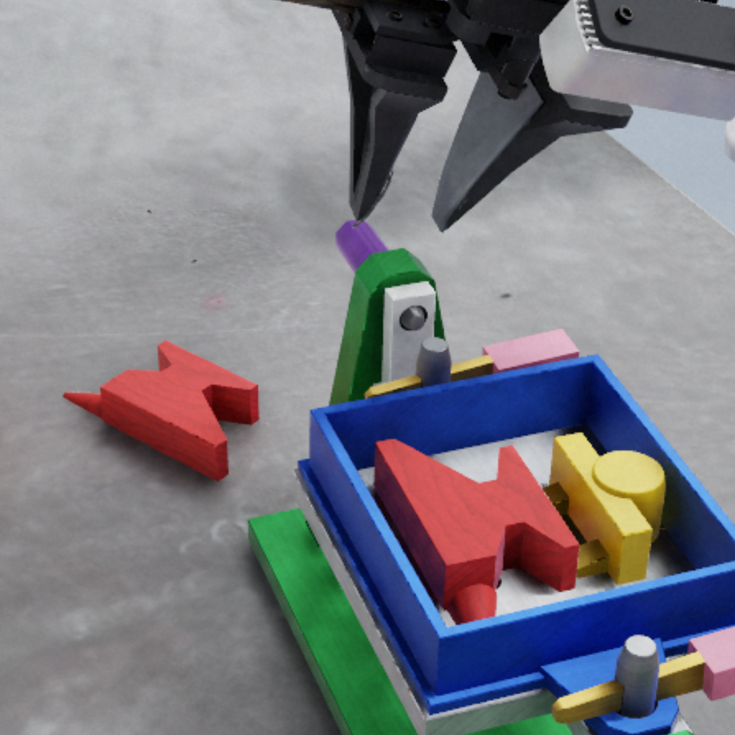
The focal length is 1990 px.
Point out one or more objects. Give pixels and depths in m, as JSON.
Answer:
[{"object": "red anvil-shaped block", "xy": [476, 541], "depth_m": 0.596}, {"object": "drag box", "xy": [461, 679], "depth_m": 0.561}, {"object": "cotter", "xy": [730, 651], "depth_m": 0.559}, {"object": "yellow block", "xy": [605, 487], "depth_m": 0.613}, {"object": "red notched block", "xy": [188, 434], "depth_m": 0.787}]

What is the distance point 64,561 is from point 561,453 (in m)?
0.22

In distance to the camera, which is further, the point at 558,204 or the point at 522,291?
the point at 558,204

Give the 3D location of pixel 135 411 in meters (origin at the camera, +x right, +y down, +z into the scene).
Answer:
(-0.094, 0.018, 0.803)

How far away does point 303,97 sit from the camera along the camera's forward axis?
1061 mm

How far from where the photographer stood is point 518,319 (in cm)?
88.6

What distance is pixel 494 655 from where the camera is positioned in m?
0.56

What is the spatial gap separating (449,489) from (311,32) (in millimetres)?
563

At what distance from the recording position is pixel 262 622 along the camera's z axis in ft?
2.37

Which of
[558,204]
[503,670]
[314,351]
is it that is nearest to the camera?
[503,670]

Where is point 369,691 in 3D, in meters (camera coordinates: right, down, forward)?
(0.001, 0.110, 0.677)

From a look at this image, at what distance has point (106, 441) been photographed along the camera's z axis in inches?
31.91

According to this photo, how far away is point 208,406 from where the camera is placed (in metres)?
0.80

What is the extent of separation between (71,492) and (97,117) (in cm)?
31.6

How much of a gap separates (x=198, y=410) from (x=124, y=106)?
30.5 cm

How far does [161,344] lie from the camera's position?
32.92 inches

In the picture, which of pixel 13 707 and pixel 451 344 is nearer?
pixel 13 707

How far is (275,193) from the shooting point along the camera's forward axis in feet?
3.21
